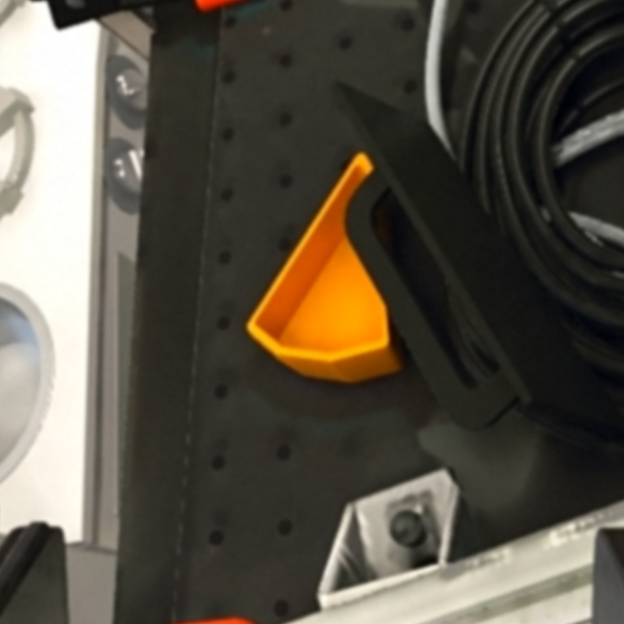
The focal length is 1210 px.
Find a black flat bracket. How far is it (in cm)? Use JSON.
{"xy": [577, 390], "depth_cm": 32.8}
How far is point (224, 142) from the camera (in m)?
0.469
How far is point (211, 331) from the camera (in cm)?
44.2
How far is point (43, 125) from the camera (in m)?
0.927
